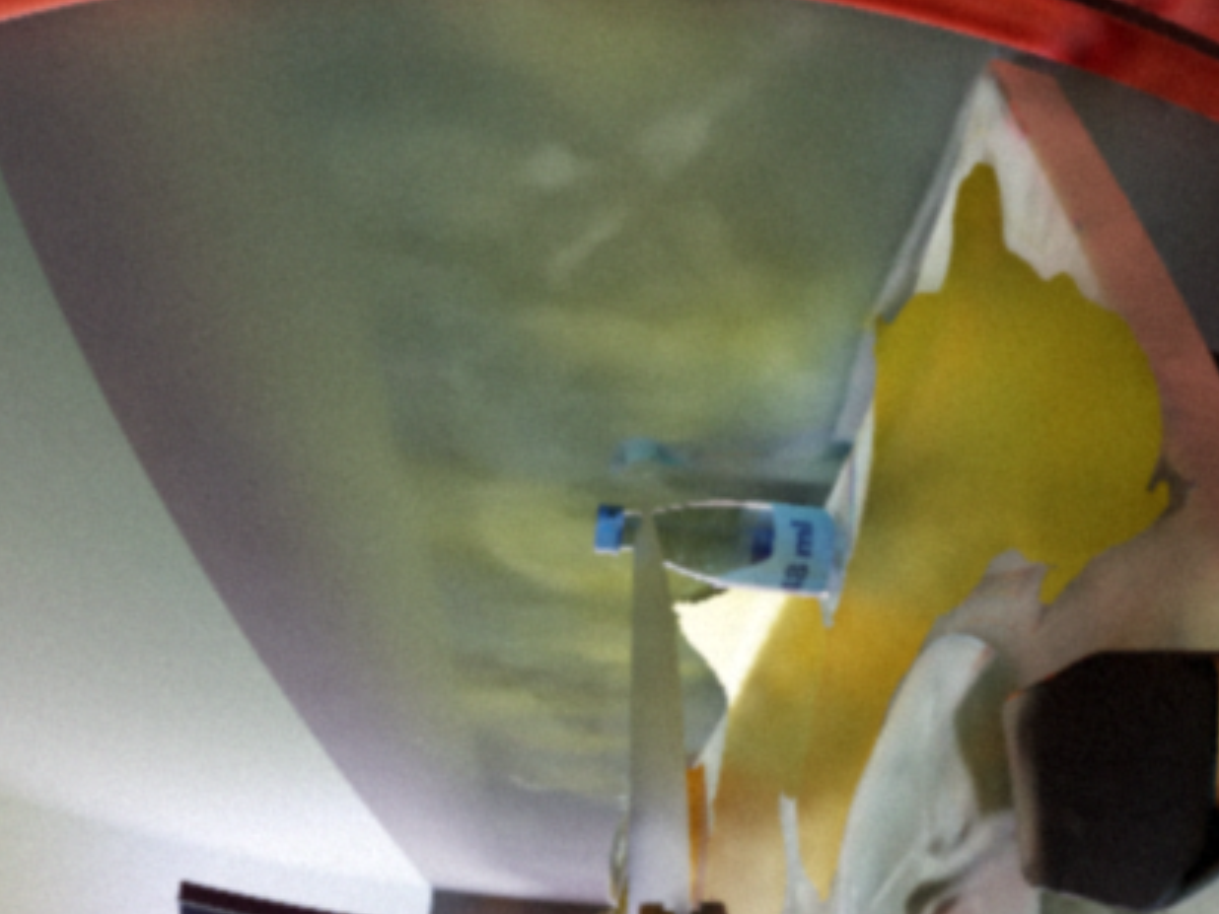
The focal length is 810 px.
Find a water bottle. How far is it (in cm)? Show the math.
Location: (806, 536)
Edge pixels: (744, 590), (753, 500)
Size in pixels = √((753 − 744)² + (590 − 500)²) = 90 px
Actual size ≈ 5.7 cm
Distance = focal length × actual size / size in pixels = 810 × 5.7 / 90 = 51.3 cm
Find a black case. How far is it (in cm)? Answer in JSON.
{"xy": [1149, 755], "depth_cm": 15.7}
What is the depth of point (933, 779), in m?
0.286
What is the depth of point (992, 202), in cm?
29.1
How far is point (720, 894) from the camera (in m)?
0.781
